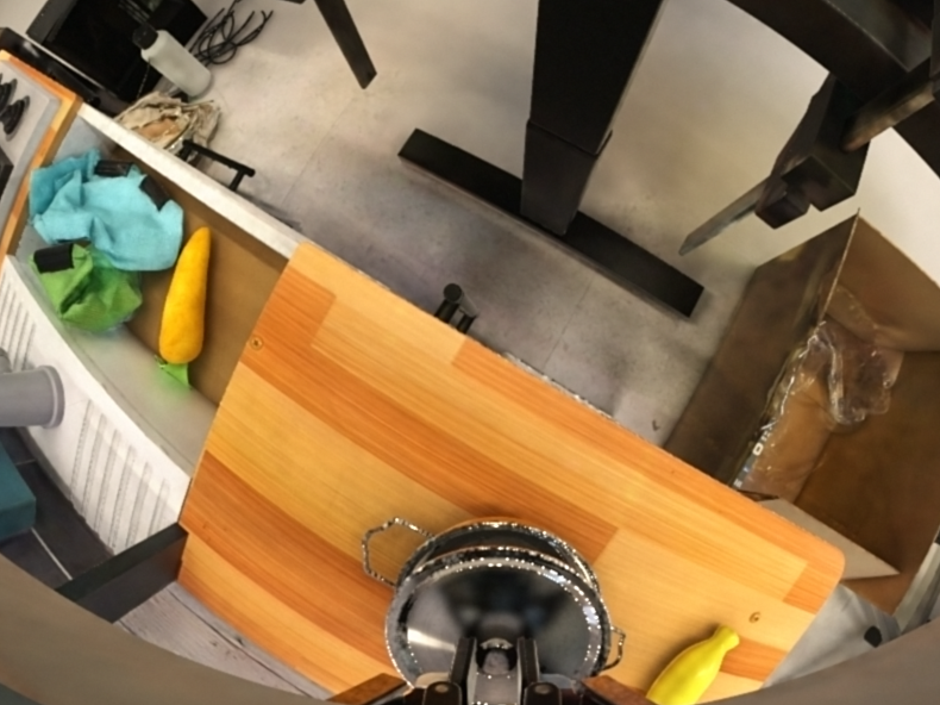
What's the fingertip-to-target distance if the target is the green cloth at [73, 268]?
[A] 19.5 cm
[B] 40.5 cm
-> [B]
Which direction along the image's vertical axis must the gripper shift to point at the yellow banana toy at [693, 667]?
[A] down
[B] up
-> [A]
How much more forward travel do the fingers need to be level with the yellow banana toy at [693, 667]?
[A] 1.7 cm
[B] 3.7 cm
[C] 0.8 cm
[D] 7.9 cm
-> [B]
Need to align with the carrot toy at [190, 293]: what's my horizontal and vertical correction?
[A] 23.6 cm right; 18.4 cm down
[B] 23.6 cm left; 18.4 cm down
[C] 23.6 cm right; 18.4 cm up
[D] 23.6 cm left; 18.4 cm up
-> [D]
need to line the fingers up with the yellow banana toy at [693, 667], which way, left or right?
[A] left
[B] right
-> [B]
